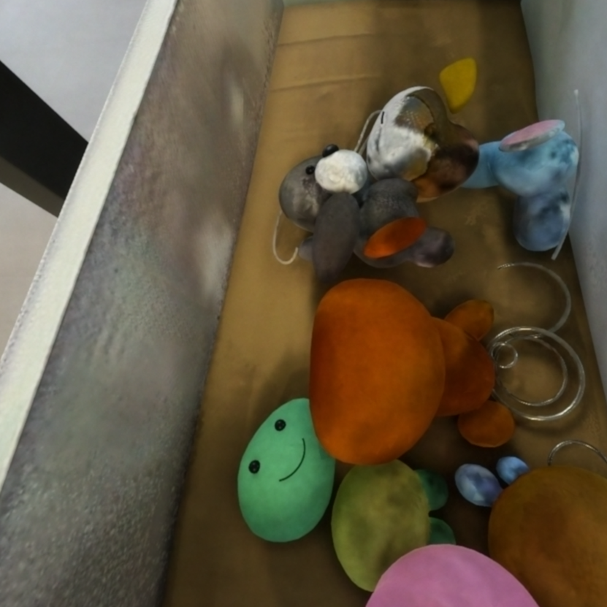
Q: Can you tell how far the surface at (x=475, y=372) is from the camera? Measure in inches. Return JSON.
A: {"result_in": 4.4}
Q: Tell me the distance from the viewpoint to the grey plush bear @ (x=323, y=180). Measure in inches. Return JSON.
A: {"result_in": 5.0}
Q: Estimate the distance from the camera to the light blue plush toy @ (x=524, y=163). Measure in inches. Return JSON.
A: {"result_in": 5.0}
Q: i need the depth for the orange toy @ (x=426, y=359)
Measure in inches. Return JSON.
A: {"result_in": 3.4}
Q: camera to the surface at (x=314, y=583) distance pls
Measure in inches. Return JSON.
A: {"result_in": 4.6}
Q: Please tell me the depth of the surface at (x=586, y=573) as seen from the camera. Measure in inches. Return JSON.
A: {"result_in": 3.1}
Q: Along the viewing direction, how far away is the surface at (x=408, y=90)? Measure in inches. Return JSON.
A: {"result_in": 5.2}
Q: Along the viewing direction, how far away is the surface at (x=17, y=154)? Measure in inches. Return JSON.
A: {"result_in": 14.0}
